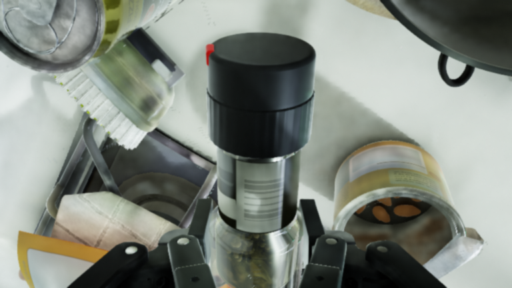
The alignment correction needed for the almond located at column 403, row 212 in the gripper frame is 4.5 inches right and 2.4 inches down.
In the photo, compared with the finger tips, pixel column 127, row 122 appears higher.
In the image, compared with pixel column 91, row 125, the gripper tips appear lower.
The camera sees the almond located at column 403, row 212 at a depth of 13.8 inches.
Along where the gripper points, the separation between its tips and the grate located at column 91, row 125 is 4.8 inches.
